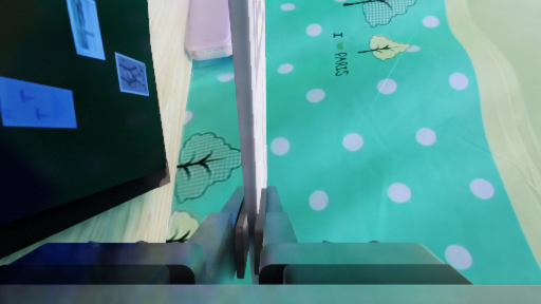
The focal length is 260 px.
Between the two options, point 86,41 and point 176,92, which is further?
point 176,92

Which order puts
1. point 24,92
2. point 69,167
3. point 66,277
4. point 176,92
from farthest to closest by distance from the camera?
point 176,92 → point 69,167 → point 24,92 → point 66,277

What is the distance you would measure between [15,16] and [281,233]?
0.687ft

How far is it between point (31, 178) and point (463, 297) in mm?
210

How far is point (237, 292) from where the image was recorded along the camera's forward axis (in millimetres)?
25

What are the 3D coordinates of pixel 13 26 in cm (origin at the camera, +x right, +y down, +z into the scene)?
(-15.3, -7.5, 15.4)

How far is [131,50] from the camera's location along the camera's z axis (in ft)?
0.879

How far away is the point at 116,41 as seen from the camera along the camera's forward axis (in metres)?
0.246

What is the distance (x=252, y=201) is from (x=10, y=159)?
15.7 cm

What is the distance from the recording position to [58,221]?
0.178 metres

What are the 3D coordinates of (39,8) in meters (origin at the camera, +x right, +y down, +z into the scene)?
(-0.153, -0.095, 0.171)

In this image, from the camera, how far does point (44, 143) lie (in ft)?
0.549

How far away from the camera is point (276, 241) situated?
0.181 ft

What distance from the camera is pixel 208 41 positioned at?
425mm

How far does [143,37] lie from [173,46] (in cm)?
10.7

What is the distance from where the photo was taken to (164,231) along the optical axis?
318mm
